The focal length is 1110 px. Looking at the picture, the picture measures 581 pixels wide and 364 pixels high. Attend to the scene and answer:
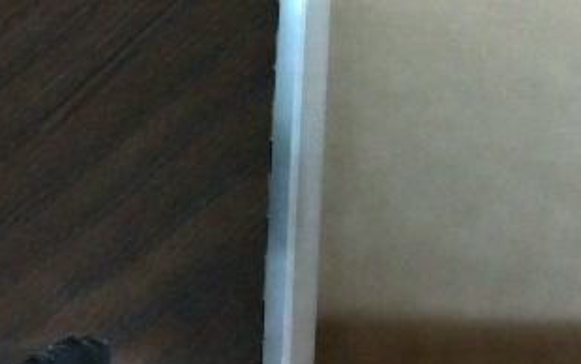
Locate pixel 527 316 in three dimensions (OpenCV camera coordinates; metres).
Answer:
(0.046, 0.026, 0.211)

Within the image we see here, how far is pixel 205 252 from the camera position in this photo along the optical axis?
21.8 cm

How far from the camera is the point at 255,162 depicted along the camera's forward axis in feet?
0.721

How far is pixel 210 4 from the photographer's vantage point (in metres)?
0.224

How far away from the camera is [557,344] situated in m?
0.210

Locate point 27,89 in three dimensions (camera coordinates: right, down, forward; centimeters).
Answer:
(-5.1, -1.8, 22.3)

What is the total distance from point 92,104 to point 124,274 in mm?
34

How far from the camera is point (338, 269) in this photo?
213 millimetres

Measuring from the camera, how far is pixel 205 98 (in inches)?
8.73

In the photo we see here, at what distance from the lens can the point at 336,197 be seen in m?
0.215

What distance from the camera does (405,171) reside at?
0.215 meters

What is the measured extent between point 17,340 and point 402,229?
7.6 centimetres

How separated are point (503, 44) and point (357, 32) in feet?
0.096

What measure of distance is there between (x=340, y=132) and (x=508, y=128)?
0.033 m

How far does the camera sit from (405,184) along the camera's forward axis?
8.46 inches

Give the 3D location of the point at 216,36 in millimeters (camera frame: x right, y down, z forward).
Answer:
(-15, -29, 223)
